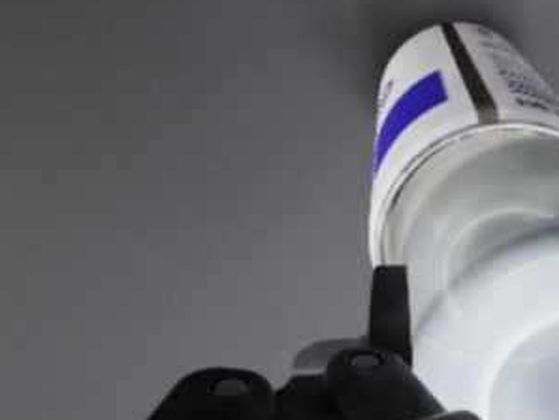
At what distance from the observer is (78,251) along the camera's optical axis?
38.5 centimetres

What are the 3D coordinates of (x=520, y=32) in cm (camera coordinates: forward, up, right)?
(33.0, 7.0, 9.5)

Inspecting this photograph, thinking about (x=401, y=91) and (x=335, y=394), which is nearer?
(x=335, y=394)

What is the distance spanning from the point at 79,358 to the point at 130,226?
0.072 m

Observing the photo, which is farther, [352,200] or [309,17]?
[352,200]

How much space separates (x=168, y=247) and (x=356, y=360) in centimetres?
26.4

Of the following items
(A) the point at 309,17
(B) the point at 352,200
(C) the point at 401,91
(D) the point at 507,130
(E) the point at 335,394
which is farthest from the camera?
(B) the point at 352,200

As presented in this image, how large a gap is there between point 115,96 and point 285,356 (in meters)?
0.136

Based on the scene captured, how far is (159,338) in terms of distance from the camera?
0.395m

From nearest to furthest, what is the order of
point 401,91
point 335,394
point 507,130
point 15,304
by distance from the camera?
point 335,394 → point 507,130 → point 401,91 → point 15,304

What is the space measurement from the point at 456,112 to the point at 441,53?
83mm

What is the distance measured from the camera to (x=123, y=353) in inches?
15.72

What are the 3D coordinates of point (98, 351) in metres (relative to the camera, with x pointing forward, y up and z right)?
(0.401, -0.065, -0.083)

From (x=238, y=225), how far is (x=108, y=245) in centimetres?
5.9

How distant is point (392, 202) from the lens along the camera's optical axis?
0.190 metres

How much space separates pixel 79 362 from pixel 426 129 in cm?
26.4

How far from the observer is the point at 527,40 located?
0.331 metres

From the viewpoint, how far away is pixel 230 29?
0.345 m

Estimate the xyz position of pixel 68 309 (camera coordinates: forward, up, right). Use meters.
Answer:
(0.395, -0.045, -0.095)

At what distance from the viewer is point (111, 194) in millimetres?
374

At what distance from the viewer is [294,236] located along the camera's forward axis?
1.214ft

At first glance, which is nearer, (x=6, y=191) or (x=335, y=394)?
(x=335, y=394)

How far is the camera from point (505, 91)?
199 millimetres
